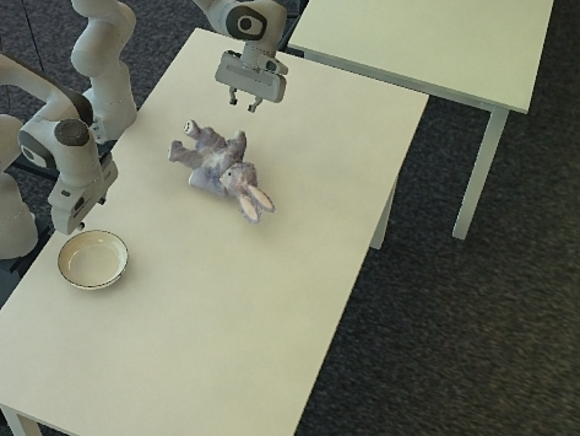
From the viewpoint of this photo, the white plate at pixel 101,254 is 2.26 m away.
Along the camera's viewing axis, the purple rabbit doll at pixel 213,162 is 2.37 m out.
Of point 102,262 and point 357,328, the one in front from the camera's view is point 102,262.
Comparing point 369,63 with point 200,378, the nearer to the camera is point 200,378.
